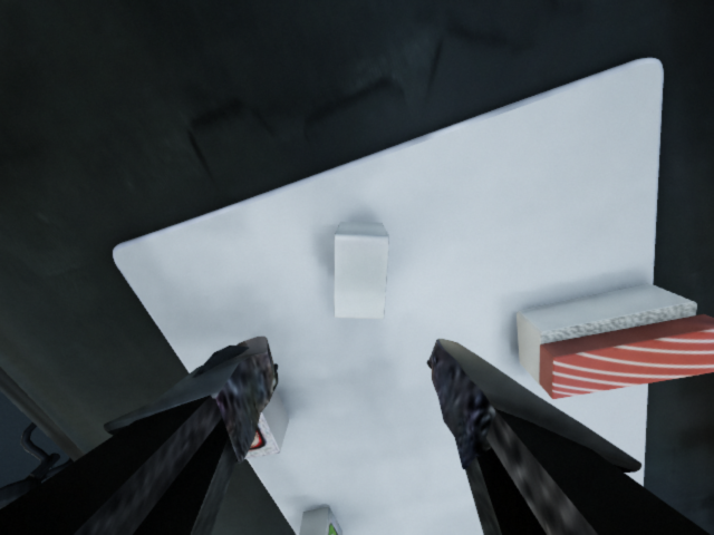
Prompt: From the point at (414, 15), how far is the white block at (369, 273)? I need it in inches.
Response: 4.3

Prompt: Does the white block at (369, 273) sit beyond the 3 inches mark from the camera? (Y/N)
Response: Y.

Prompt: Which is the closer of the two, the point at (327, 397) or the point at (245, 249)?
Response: point at (245, 249)

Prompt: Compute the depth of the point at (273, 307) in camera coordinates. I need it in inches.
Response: 5.9

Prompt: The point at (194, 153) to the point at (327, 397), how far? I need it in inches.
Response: 6.2

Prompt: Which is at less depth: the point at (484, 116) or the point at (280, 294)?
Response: point at (484, 116)

